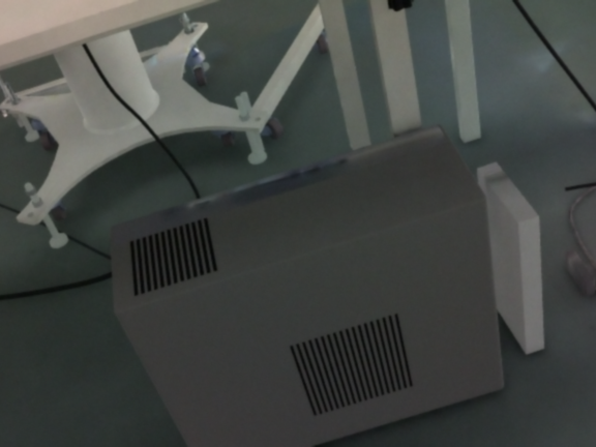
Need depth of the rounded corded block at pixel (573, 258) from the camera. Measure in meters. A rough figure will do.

Roughly 1.5 meters.

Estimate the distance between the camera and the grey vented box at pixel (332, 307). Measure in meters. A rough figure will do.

Roughly 1.1 meters.

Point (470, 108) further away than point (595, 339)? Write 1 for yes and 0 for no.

1

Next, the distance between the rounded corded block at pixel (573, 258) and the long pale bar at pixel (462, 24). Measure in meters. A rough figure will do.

Roughly 0.5 meters.

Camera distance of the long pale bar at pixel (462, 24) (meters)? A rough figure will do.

Roughly 1.6 meters.

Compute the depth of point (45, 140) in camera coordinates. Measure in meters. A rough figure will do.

Roughly 2.1 meters.

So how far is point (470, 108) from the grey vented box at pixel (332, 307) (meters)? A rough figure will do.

Roughly 0.8 meters.

